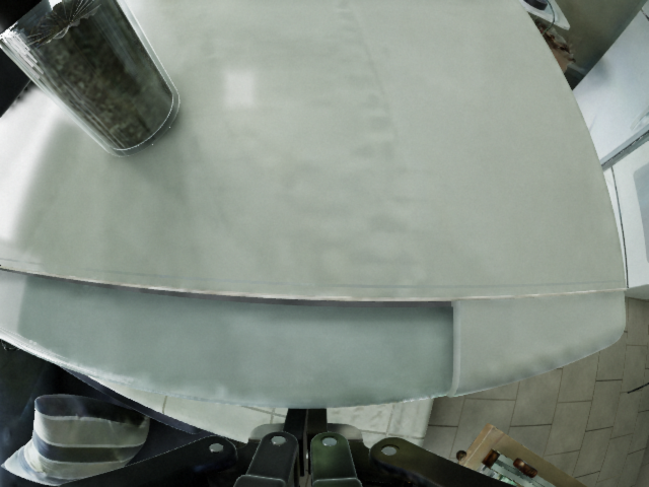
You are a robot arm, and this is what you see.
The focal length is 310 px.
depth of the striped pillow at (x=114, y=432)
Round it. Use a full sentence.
In camera coordinates, the striped pillow at (x=114, y=432) has a depth of 60 cm.

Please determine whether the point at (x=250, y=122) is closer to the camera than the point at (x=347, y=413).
yes

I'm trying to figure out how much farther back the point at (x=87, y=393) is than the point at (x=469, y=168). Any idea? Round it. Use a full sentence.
Relative to the camera, the point at (x=87, y=393) is deeper than the point at (x=469, y=168) by 68 cm.

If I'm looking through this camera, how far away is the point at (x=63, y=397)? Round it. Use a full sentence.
The point at (x=63, y=397) sits 50 cm from the camera.

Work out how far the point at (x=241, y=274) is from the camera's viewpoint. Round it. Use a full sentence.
From the viewpoint of this photo, the point at (x=241, y=274) is 10 cm away.

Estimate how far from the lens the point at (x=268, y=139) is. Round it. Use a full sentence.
The distance between the lens and the point at (x=268, y=139) is 11 cm.

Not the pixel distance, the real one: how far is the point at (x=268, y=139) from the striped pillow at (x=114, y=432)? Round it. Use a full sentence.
The direct distance between the point at (x=268, y=139) and the striped pillow at (x=114, y=432) works out to 94 cm.

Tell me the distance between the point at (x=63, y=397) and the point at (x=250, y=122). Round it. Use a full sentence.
As the crow flies, the point at (x=63, y=397) to the point at (x=250, y=122) is 85 cm.

